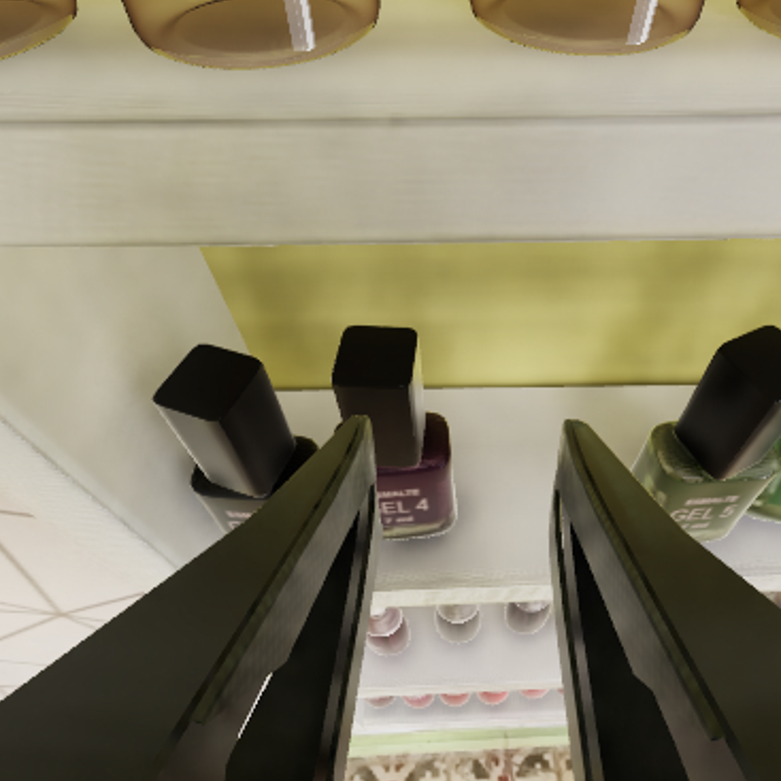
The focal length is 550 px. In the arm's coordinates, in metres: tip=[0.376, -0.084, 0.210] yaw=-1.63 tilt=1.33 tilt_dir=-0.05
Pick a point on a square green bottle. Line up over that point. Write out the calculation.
Square green bottle: at (707, 439)
Going straight down, the gripper lands at: (473, 679)
Gap right in the image ≈ 0.059 m
Gap up in the image ≈ 0.021 m
Image right, in the arm's axes = (cos(yaw), sin(yaw)) = (cos(-1.63), sin(-1.63)) = (-0.059, -0.998)
Image up, in the arm's axes = (-sin(yaw), cos(yaw)) = (0.998, -0.059)
Move = gap right · image right + gap up · image up = 0.059 · (-0.059, -0.998) + 0.021 · (0.998, -0.059) = (0.017, -0.060) m
New position = tip + move = (0.376, -0.084) + (0.017, -0.060) = (0.393, -0.144) m
Distance to move = √(0.017² + (-0.060)²) = 0.062 m
Lined up before the move (within 0.02 m)? 0.062 ≥ 0.02, so no
